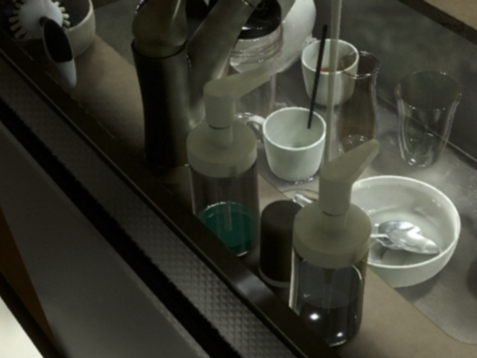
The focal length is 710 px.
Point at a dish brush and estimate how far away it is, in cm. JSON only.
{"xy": [49, 25], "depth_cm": 78.8}
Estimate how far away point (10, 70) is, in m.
0.689
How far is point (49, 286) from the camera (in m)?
1.152
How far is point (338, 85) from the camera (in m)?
1.085
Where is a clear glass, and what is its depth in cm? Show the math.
Location: (430, 98)
Edge pixels: (428, 70), (428, 165)
Span in pixels = 165 − 70 = 95 px
Real span ≈ 13.1 cm
Depth = focal length × real span ÷ span in pixels = 710 × 13.1 ÷ 95 = 97.9 cm
